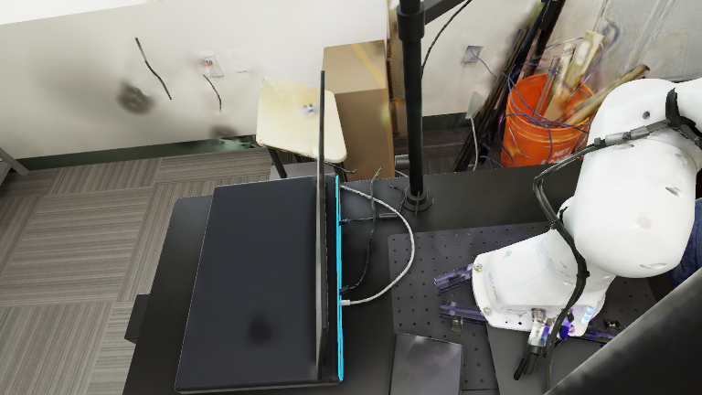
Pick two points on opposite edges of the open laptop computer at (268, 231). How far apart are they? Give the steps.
Physical span: about 30.2 cm
Edges: (204, 232), (340, 230)
Span in the image = sqrt((340 - 204)^2 + (232 - 230)^2) = 136 px
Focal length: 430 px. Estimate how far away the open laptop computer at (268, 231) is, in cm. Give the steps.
Distance from the camera = focal length * physical span / span in the image = 430 * 30.2 / 136 = 95.5 cm
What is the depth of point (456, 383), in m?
0.679
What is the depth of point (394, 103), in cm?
189.7
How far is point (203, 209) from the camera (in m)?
1.017
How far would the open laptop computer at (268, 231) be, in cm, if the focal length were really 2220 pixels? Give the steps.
Distance from the camera = focal length * physical span / span in the image = 2220 * 30.2 / 136 = 493.0 cm
